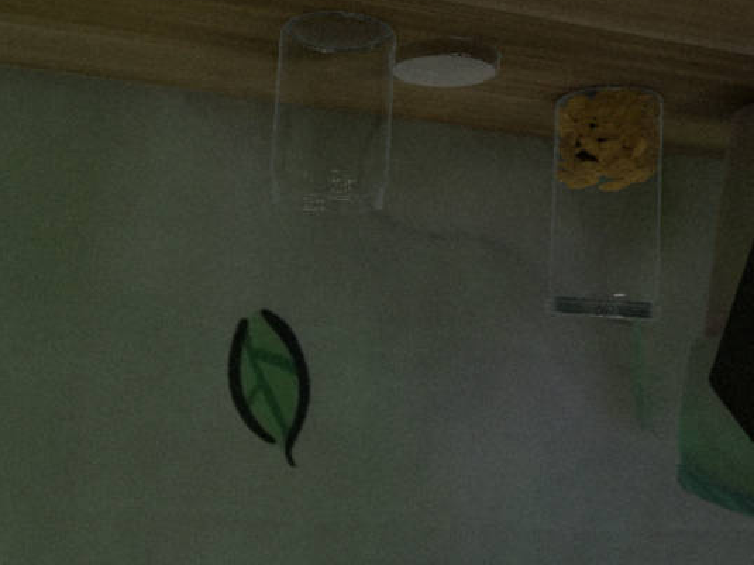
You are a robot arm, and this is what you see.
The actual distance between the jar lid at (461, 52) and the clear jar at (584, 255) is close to 0.17 m.
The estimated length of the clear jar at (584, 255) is 0.15 m.
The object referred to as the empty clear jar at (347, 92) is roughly 0.12 m long.
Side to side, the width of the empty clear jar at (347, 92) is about 0.07 m.
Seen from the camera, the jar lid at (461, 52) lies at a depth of 0.42 m.
